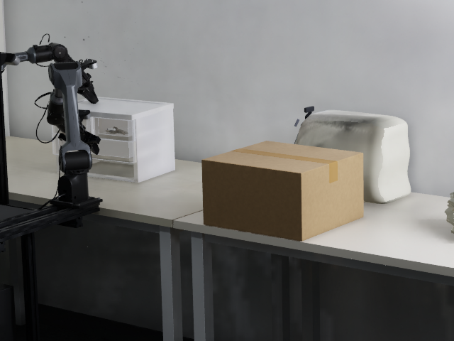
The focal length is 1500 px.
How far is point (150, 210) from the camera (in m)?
4.689
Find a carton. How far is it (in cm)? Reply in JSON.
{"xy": [327, 197], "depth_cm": 436.6}
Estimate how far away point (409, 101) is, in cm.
479.0
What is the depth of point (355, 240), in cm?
428.8
